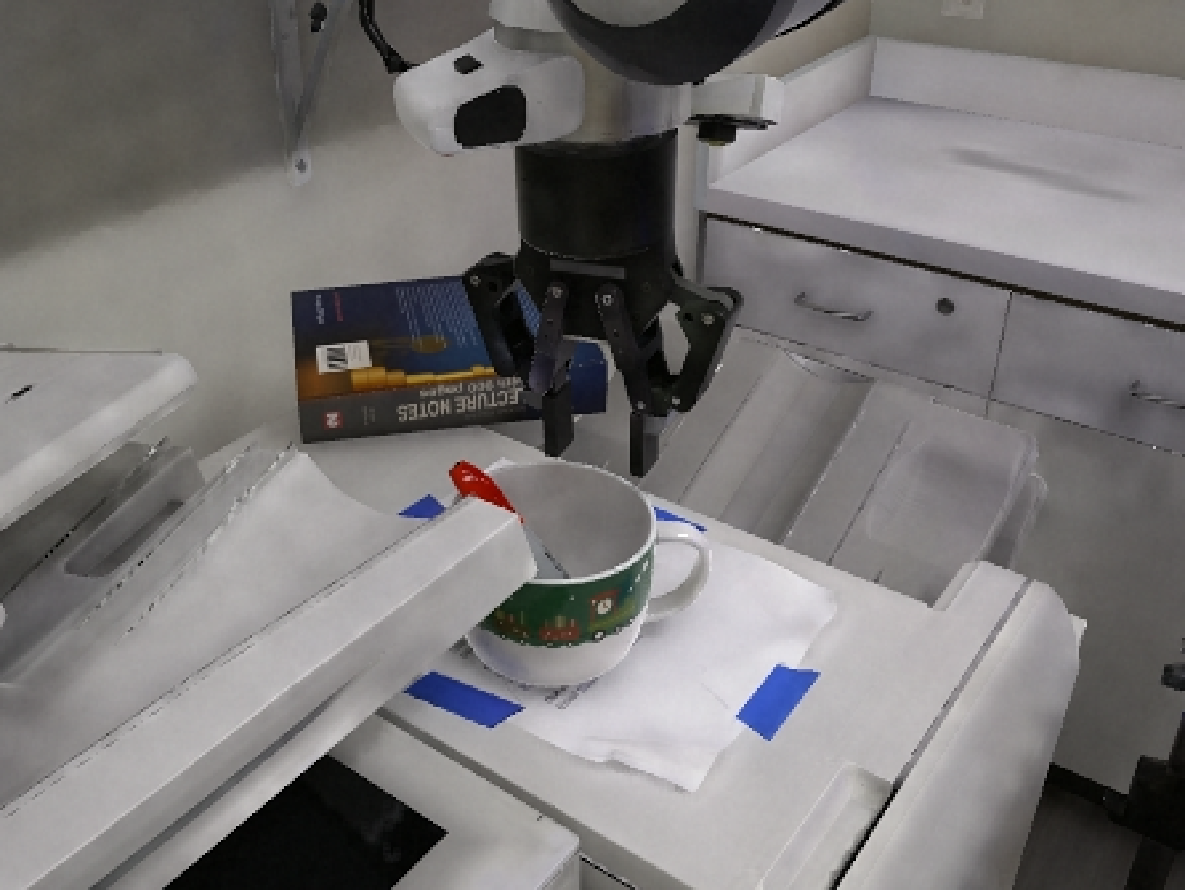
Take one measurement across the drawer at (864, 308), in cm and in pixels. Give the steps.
Actual span ≈ 44.1 cm
Edges: (704, 269), (1001, 343)
Apparent span = √((1001 − 704)² + (343 − 269)²) = 306 px
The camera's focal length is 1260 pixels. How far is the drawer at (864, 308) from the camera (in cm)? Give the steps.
Distance = focal length × actual span ÷ apparent span = 1260 × 44.1 ÷ 306 = 181.6 cm
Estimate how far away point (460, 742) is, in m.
0.692
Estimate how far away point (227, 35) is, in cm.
109.1
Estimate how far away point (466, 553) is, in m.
0.513
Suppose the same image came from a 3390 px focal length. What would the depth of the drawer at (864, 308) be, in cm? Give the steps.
Distance = focal length × actual span ÷ apparent span = 3390 × 44.1 ÷ 306 = 488.6 cm
